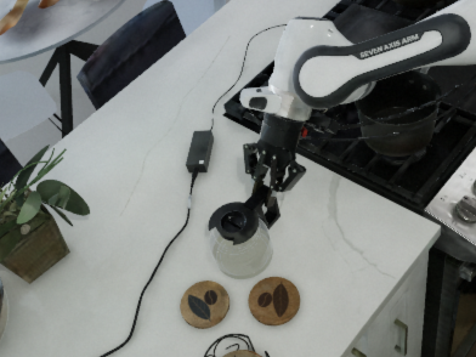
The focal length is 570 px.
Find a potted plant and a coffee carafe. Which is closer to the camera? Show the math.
Potted plant: at (35, 232), depth ≈ 117.4 cm
Coffee carafe: at (244, 247), depth ≈ 103.5 cm
Compare the depths: 103.5 < 117.4
Closer to the camera: coffee carafe
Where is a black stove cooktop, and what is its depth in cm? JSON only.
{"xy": [332, 157], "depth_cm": 125.1}
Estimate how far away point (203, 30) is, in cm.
174.3
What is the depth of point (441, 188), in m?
1.137
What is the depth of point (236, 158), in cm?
135.0
